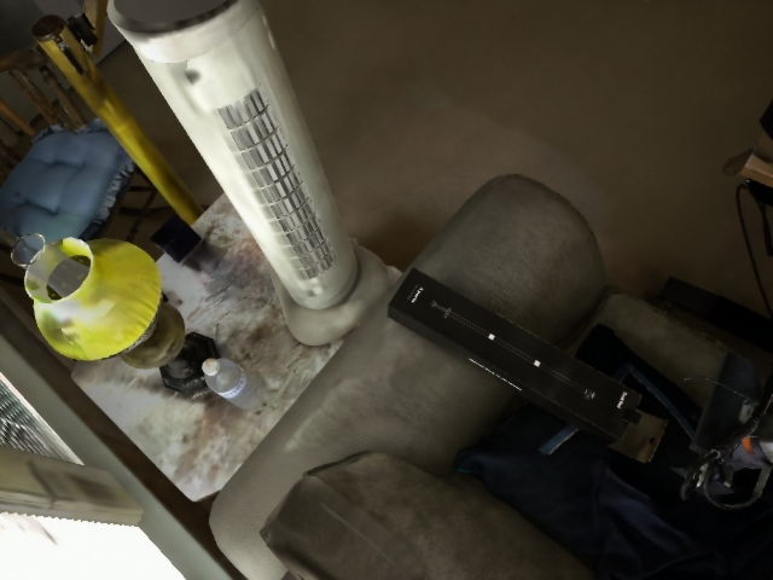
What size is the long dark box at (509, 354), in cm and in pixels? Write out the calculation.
Actual size ≈ 50.7 cm
Edges: (398, 289), (659, 441)
Size in pixels = sqrt((659 - 398)^2 + (441 - 289)^2) = 302 px
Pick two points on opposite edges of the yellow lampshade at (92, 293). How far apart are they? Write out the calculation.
Actual size ≈ 19.0 cm
Edges: (90, 359), (94, 240)
Size in pixels = sqrt((94 - 90)^2 + (359 - 240)^2) = 119 px
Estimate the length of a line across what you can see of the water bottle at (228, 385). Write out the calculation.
Actual size ≈ 6.3 cm
Edges: (222, 396), (241, 368)
Size in pixels = sqrt((241 - 222)^2 + (396 - 368)^2) = 34 px
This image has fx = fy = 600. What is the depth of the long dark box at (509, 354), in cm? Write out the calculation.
Depth = focal length * actual size / size in pixels = 600 * 50.7 / 302 = 100.7 cm
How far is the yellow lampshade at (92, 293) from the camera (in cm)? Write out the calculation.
Depth = focal length * actual size / size in pixels = 600 * 19.0 / 119 = 95.8 cm
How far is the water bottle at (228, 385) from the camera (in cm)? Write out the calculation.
Depth = focal length * actual size / size in pixels = 600 * 6.3 / 34 = 111.2 cm
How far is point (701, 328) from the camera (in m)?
1.734
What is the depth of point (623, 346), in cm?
121.1
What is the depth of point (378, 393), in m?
1.060
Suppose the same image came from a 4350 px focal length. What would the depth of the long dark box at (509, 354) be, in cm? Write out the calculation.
Depth = focal length * actual size / size in pixels = 4350 * 50.7 / 302 = 730.3 cm
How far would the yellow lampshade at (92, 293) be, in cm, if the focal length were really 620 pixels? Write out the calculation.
Depth = focal length * actual size / size in pixels = 620 * 19.0 / 119 = 99.0 cm
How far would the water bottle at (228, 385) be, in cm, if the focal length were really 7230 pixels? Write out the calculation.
Depth = focal length * actual size / size in pixels = 7230 * 6.3 / 34 = 1339.7 cm
